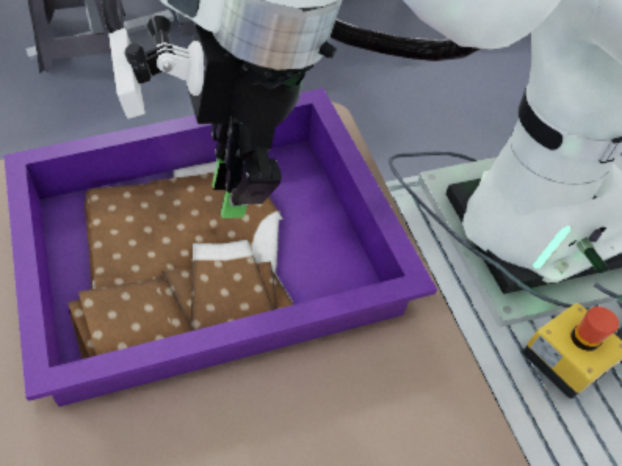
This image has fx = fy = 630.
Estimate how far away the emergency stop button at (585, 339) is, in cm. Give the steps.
Actual size ≈ 11.0 cm
Endpoints: (543, 374), (616, 315)
Size in pixels = sqrt((616 - 543)^2 + (374 - 315)^2) = 94 px
Depth = focal length * actual size / size in pixels = 630 * 11.0 / 94 = 73.7 cm
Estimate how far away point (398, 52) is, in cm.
59.9
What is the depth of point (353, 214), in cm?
68.5
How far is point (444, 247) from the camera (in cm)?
84.5
